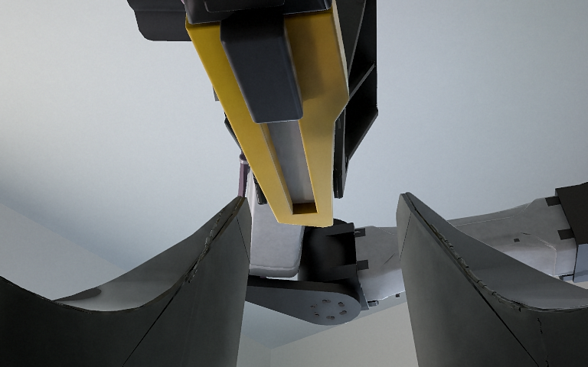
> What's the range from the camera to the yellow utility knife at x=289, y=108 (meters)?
Relative to the camera, the yellow utility knife at x=289, y=108 sits at a depth of 0.126m.
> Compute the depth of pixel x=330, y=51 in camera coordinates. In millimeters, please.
From the lens, pixel x=330, y=51 is about 115mm away.
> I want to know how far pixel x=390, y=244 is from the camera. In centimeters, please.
In this image, the depth of pixel x=390, y=244 is roughly 52.9cm.
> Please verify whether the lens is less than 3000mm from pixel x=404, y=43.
Yes
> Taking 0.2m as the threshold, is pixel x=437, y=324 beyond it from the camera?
No
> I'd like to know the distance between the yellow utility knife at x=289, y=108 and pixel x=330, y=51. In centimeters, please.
Taking depth into account, the yellow utility knife at x=289, y=108 and pixel x=330, y=51 are 1.8cm apart.
